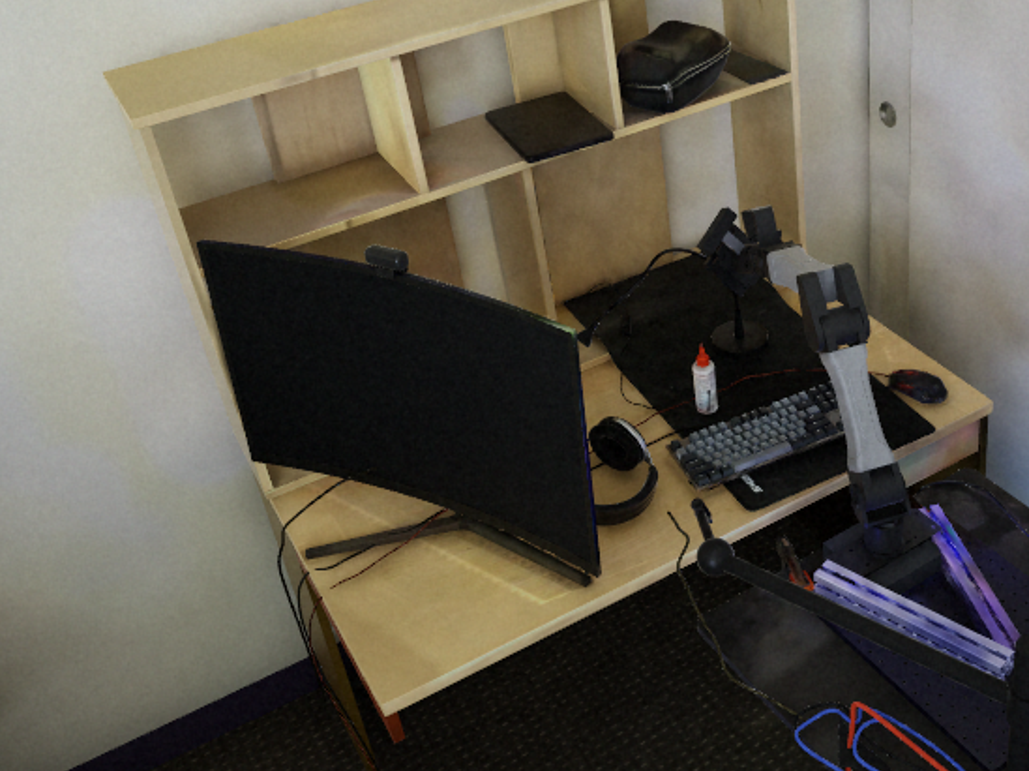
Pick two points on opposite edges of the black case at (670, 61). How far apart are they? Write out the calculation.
Physical span ≈ 16.4 cm
Edges: (652, 30), (693, 100)
Span in the image = √((693 − 652)² + (100 − 30)²) = 81 px
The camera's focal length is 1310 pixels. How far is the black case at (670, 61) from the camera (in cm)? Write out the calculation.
Distance = focal length × physical span ÷ span in the image = 1310 × 16.4 ÷ 81 = 265.2 cm
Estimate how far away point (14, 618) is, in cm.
253.2
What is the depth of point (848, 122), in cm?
313.2
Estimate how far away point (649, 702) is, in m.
2.89
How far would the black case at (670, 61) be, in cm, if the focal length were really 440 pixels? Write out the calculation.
Distance = focal length × physical span ÷ span in the image = 440 × 16.4 ÷ 81 = 89.1 cm
